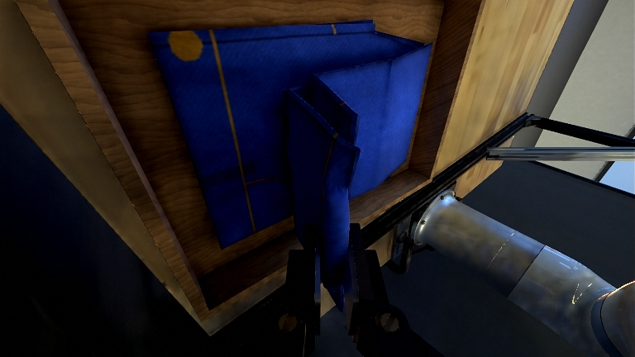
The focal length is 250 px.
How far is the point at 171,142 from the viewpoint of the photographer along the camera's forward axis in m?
0.154

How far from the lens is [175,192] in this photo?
16.9 cm

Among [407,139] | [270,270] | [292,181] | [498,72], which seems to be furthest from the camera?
[498,72]

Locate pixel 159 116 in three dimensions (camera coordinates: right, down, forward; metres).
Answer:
(-0.092, -0.036, 0.144)

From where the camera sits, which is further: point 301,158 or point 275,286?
point 275,286

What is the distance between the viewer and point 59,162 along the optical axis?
130 millimetres

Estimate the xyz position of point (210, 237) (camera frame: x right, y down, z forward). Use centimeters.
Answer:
(-8.8, 4.9, 20.4)

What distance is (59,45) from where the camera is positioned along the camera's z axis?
0.086m

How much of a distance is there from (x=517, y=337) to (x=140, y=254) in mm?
901

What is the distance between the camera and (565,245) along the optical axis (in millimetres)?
891

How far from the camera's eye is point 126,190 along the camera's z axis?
0.392 feet

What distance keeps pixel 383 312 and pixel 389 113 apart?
0.578ft

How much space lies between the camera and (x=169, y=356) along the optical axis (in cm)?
59.0

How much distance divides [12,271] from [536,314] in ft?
2.318

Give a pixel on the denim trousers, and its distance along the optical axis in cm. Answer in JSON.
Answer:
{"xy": [318, 153], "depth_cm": 12.4}

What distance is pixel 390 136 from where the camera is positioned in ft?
0.807

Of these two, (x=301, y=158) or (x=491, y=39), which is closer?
(x=301, y=158)

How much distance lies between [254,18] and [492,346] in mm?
879
